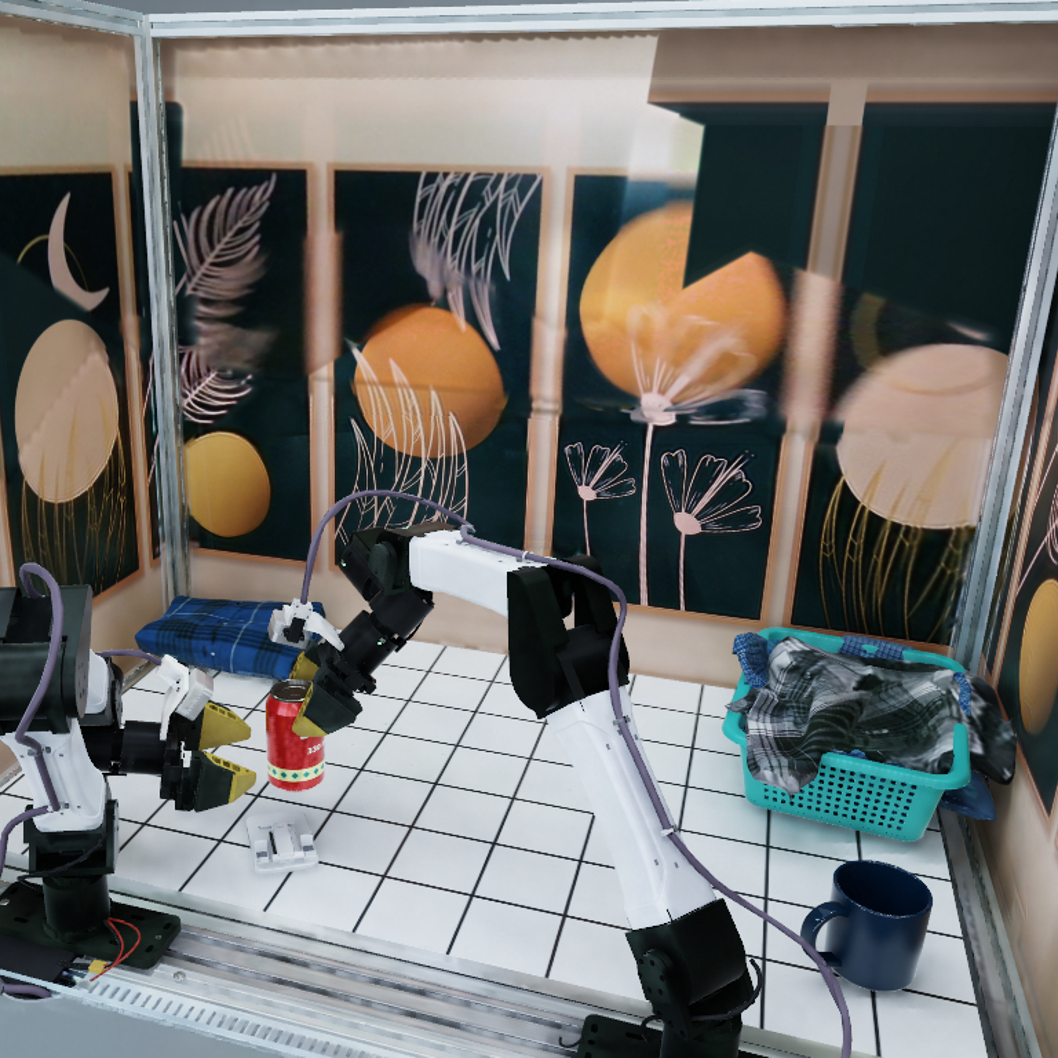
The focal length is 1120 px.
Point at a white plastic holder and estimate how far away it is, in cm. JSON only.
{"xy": [281, 842], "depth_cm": 125.9}
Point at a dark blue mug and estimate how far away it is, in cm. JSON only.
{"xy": [889, 898], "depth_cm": 111.9}
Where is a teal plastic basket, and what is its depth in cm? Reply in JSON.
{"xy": [916, 812], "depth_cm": 127.6}
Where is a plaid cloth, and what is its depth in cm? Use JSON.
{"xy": [784, 736], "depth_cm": 129.7}
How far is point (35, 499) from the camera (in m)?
1.53
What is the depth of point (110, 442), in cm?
169.8
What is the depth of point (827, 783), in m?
1.31
